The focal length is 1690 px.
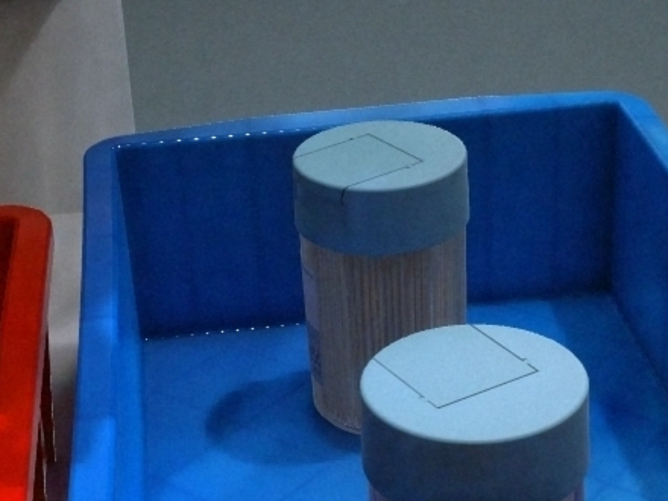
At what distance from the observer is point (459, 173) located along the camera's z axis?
0.47 meters

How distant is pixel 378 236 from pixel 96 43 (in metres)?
0.88

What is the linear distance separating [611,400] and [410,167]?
0.329ft

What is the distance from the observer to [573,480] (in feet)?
1.19

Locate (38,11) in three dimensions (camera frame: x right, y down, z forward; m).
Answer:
(-0.224, -0.182, 1.286)

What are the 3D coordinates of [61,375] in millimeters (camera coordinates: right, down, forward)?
(-88, 41, 549)

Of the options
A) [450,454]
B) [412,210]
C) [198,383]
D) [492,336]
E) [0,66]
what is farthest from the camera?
[0,66]

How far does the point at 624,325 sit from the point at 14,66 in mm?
807

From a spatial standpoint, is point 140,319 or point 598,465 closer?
point 598,465

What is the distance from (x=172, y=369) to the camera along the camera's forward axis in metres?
0.54

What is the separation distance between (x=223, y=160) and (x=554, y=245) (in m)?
0.11

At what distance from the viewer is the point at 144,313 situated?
55.5 cm

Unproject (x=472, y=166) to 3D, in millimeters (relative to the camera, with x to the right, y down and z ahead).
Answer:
(45, -27, 546)

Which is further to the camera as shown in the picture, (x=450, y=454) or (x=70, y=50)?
(x=70, y=50)

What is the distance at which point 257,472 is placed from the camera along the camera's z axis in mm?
485

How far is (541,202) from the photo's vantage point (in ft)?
1.82

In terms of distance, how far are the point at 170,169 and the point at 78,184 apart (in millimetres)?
730

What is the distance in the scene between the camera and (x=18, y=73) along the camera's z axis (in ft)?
4.15

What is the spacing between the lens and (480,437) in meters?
0.35

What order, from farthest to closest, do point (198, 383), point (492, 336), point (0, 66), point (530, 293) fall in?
point (0, 66) > point (530, 293) > point (198, 383) > point (492, 336)

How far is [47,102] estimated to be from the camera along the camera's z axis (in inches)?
49.72

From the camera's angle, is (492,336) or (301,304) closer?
(492,336)

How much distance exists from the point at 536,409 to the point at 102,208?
0.18 metres
